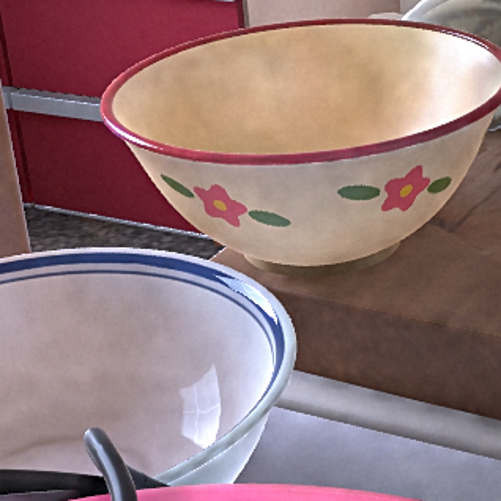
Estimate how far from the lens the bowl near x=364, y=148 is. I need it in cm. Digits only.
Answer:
56.6
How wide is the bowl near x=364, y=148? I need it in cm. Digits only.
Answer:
14.7
